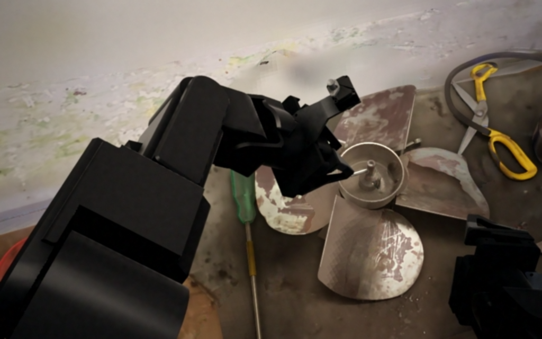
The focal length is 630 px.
1. Pixel (8,286) is it farther from camera than the yellow handled shears @ (522,158)?
no
2. is the dark cable @ (473,62) closer than 700 millimeters to the camera
no
3. If you measured straight from the dark cable @ (473,62) to the yellow handled shears @ (522,158) with a ruler, what would you get? Answer in mm.
Looks like 180 millimeters.
4. Which is nearest the camera out of the green screwdriver @ (243,202) and pixel (116,219)?
Pixel (116,219), I think.
5. Need depth of pixel (451,112) from the camera. Answer in mm.
About 925 millimeters.
